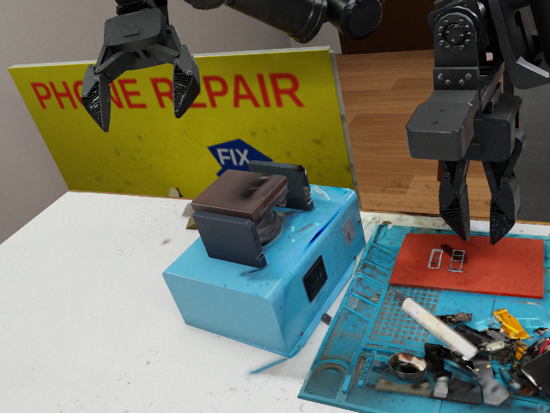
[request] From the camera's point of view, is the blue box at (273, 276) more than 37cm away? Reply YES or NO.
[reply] YES.
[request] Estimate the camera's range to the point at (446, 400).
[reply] 50.5cm.
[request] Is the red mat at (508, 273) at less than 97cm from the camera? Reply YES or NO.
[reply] YES.
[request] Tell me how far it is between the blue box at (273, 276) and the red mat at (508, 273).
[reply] 27.9cm.
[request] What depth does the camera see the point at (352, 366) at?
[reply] 56.2cm.
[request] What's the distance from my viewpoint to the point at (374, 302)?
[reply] 64.1cm.
